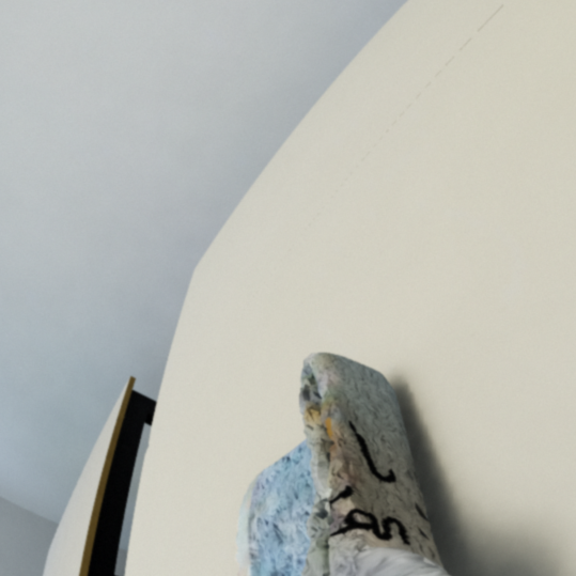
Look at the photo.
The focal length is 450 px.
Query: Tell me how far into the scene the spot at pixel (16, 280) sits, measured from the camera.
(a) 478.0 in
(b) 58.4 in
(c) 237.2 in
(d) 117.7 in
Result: (b) 58.4 in
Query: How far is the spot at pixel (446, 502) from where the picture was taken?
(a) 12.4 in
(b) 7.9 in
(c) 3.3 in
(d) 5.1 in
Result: (d) 5.1 in
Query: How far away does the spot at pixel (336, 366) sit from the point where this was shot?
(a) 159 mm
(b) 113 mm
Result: (a) 159 mm
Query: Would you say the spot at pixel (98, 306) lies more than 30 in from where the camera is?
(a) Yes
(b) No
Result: (a) Yes
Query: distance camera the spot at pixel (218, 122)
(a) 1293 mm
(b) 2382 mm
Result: (a) 1293 mm
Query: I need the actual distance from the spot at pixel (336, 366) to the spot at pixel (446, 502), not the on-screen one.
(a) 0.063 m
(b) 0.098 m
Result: (a) 0.063 m
